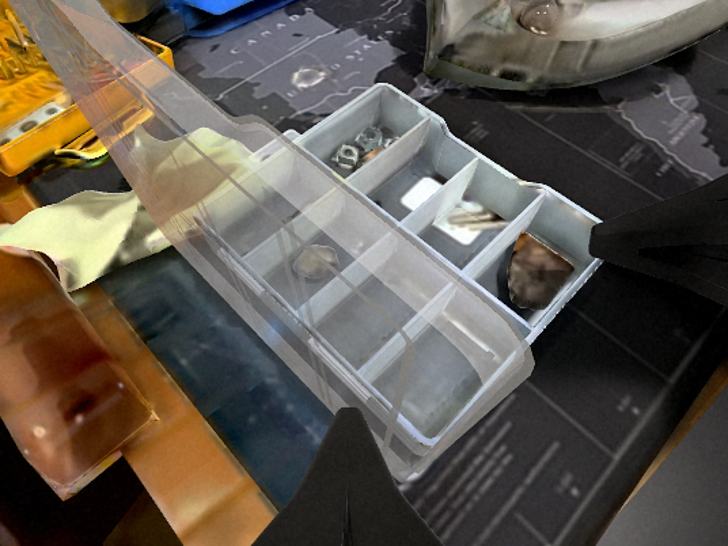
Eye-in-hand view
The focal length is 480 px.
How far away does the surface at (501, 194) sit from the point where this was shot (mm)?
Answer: About 208 mm
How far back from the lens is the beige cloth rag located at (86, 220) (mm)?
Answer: About 188 mm
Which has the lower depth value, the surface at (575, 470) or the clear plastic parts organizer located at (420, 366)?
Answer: The clear plastic parts organizer located at (420, 366)
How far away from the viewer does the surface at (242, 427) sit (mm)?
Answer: About 173 mm
